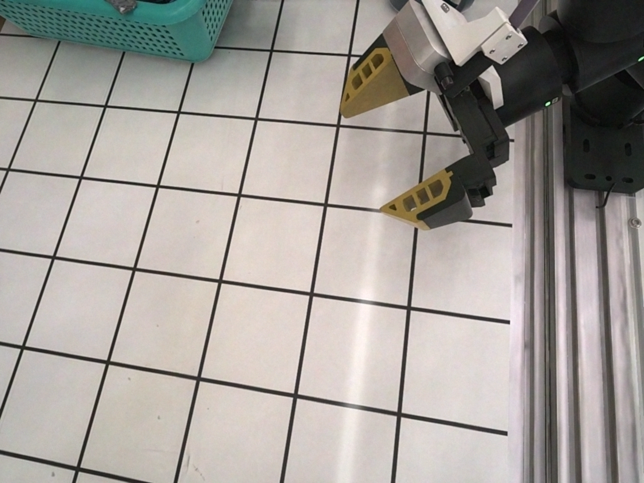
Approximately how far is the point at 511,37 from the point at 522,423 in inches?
13.42

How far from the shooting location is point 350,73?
0.315 m

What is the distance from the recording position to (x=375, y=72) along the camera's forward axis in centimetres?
29.7

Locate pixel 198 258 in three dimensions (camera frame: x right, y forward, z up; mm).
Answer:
(-135, 414, -18)

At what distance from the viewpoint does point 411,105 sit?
0.442m

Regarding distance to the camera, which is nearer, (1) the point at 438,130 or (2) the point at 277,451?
(2) the point at 277,451

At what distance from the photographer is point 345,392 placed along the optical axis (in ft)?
1.194

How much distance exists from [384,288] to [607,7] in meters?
0.269

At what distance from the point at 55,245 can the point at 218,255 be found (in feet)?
0.639

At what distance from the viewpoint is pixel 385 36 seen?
0.225m

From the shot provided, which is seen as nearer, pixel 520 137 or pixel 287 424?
pixel 287 424

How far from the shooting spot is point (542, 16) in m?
0.484

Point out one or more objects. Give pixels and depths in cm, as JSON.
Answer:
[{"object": "teal plastic basket", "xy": [178, 20], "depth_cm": 37.6}]

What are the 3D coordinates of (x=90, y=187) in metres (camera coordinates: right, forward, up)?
(-0.276, 0.451, 0.064)

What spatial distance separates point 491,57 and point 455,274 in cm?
23.4

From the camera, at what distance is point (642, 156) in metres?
0.385

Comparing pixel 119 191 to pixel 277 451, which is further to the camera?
pixel 119 191

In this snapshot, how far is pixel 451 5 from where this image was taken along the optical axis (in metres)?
0.441
